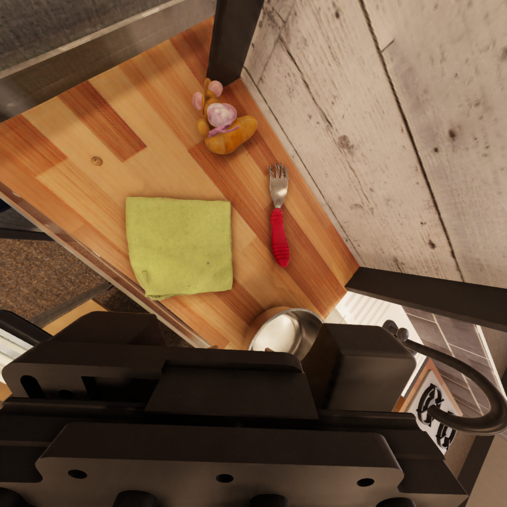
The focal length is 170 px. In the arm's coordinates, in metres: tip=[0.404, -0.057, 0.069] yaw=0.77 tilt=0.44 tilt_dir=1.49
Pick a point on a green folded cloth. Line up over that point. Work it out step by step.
Green folded cloth: at (191, 257)
Spot straight below the gripper: (225, 316)
Gap right in the image ≈ -0.043 m
Gap up in the image ≈ 0.074 m
Image right, in the arm's axes = (cos(yaw), sin(yaw)) = (cos(0.77), sin(0.77)) = (0.718, 0.696)
Image up, in the arm's axes = (-sin(yaw), cos(yaw)) = (-0.696, 0.718)
Move = gap right * image right + gap up * image up = -0.043 * (0.718, 0.696) + 0.074 * (-0.696, 0.718) = (-0.082, 0.023) m
Goal = tip + move = (0.404, -0.057) + (-0.082, 0.023) = (0.322, -0.034) m
Distance to move = sqrt((-0.082)^2 + 0.023^2) = 0.085 m
Lined up already (within 0.02 m)? 0.085 >= 0.02, so no
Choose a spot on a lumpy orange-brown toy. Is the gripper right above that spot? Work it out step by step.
Lumpy orange-brown toy: at (227, 127)
Spot straight below the gripper: (225, 316)
Gap right in the image ≈ -0.016 m
Gap up in the image ≈ 0.205 m
Image right, in the arm's axes = (cos(yaw), sin(yaw)) = (cos(0.77), sin(0.77)) = (0.718, 0.696)
Image up, in the arm's axes = (-sin(yaw), cos(yaw)) = (-0.696, 0.718)
Move = gap right * image right + gap up * image up = -0.016 * (0.718, 0.696) + 0.205 * (-0.696, 0.718) = (-0.154, 0.136) m
Goal = tip + move = (0.404, -0.057) + (-0.154, 0.136) = (0.250, 0.079) m
Distance to move = sqrt((-0.154)^2 + 0.136^2) = 0.205 m
Lined up (within 0.02 m)? 0.205 >= 0.02, so no
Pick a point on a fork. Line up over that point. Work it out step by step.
Fork: at (280, 193)
Spot straight below the gripper: (225, 316)
Gap right in the image ≈ 0.060 m
Gap up in the image ≈ 0.159 m
Image right, in the arm's axes = (cos(yaw), sin(yaw)) = (cos(0.77), sin(0.77)) = (0.718, 0.696)
Image up, in the arm's axes = (-sin(yaw), cos(yaw)) = (-0.696, 0.718)
Move = gap right * image right + gap up * image up = 0.060 * (0.718, 0.696) + 0.159 * (-0.696, 0.718) = (-0.068, 0.156) m
Goal = tip + move = (0.404, -0.057) + (-0.068, 0.156) = (0.336, 0.099) m
Distance to move = sqrt((-0.068)^2 + 0.156^2) = 0.170 m
Lined up already (within 0.02 m)? 0.170 >= 0.02, so no
